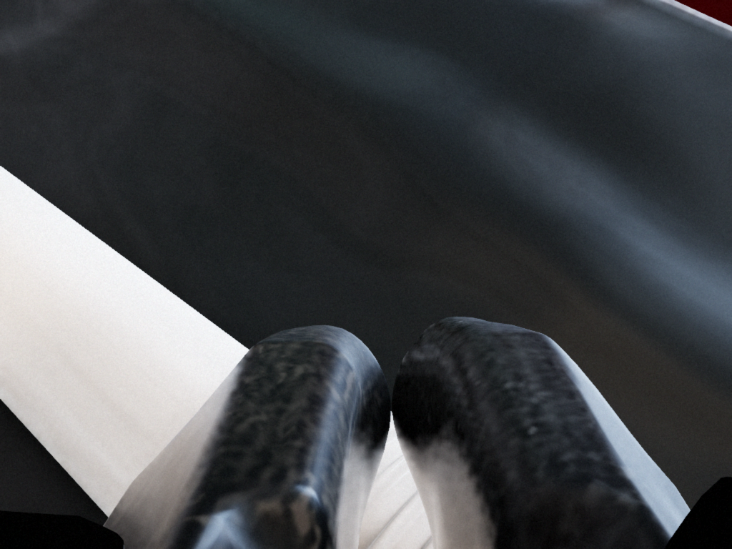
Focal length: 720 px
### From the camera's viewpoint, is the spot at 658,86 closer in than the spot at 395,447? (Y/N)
N

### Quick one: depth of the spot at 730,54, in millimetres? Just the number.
262

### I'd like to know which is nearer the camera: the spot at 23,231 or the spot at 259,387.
spot at 259,387

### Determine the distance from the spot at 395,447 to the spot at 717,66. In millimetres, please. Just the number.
214

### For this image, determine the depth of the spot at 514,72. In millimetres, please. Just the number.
254

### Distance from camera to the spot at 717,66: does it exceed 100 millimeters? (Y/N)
Y

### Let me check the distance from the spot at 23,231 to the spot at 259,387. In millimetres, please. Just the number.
115

